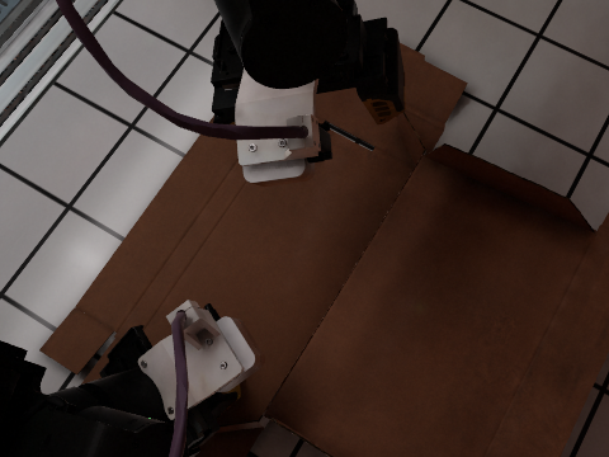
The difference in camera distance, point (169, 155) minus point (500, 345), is 5.8 inches.
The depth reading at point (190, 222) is 26.7 inches.
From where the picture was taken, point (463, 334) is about 22.3 inches away.
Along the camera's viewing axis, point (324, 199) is 26.8 inches out.
